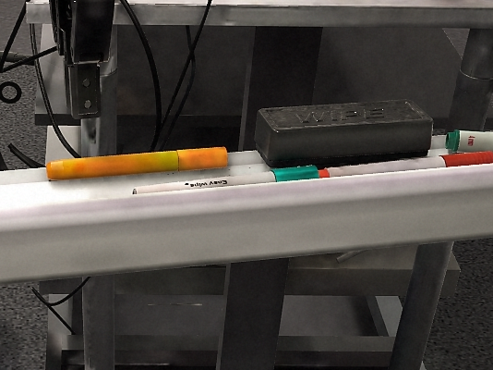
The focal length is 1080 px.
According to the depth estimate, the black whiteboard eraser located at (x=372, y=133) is 0.807 meters from the camera.
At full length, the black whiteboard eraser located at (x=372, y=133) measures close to 0.133 meters.
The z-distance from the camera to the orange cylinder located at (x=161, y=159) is 0.820 meters.
